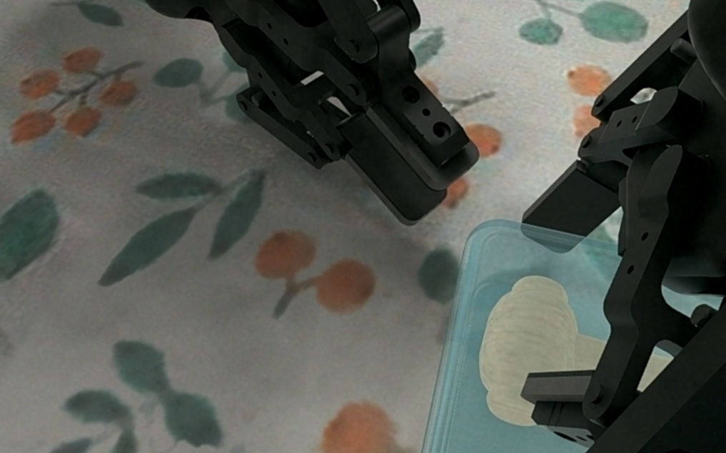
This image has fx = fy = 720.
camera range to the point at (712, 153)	7 in
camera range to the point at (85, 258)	12 in
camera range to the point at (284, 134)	12 in
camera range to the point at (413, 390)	10 in
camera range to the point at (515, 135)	13 in
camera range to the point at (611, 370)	7 in
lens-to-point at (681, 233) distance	7 in
